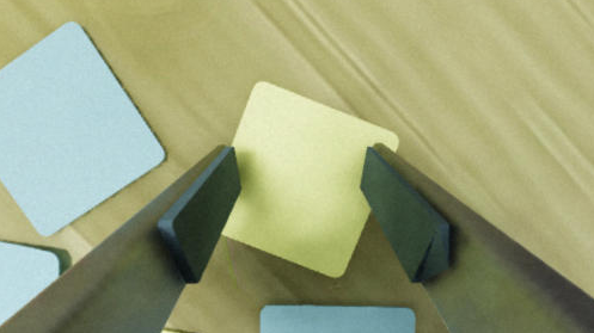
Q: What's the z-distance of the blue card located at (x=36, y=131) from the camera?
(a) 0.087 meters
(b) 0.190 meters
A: (a)
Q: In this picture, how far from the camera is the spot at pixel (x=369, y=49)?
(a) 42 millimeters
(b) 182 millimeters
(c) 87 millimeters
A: (c)
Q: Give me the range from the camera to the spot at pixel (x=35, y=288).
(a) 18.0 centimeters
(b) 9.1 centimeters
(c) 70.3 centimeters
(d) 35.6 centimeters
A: (b)
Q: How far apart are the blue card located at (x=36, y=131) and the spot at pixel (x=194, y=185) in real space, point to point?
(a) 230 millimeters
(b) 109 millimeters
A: (b)
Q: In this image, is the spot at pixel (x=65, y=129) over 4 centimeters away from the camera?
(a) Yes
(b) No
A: (a)
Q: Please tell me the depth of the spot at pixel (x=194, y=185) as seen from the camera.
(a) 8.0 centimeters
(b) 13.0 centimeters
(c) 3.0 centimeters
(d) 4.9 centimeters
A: (d)
